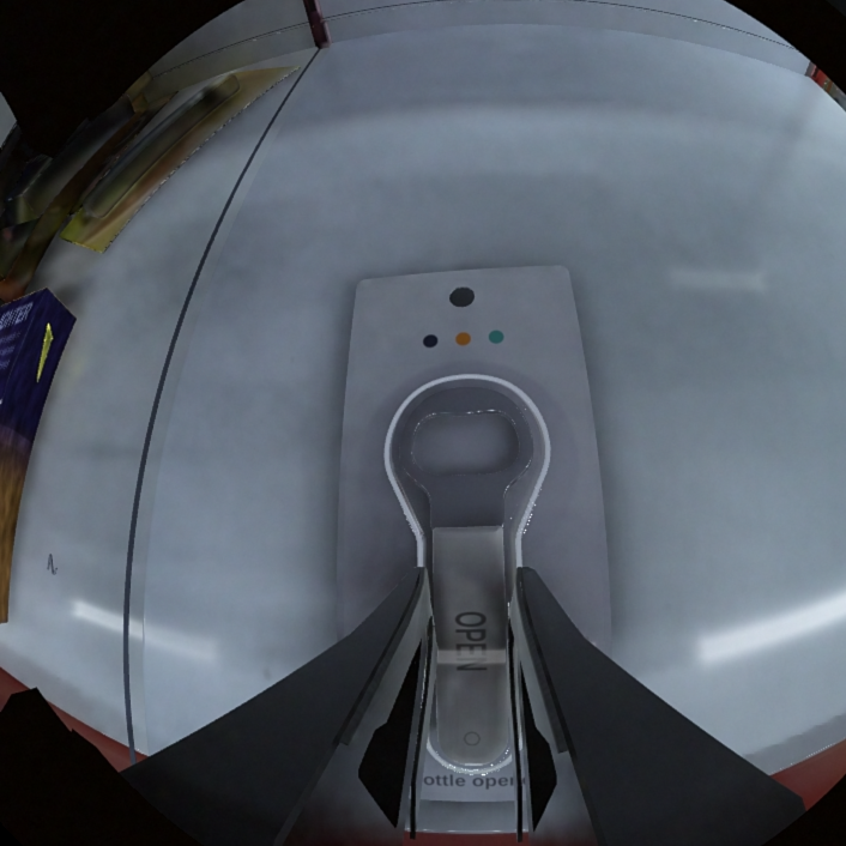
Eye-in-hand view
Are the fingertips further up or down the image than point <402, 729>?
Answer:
Up
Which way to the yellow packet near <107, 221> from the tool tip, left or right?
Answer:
Left
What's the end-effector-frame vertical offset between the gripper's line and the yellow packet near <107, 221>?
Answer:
11.5 centimeters up
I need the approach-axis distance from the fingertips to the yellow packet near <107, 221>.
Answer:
14.4 centimeters
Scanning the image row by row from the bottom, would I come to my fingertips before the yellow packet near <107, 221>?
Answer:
Yes
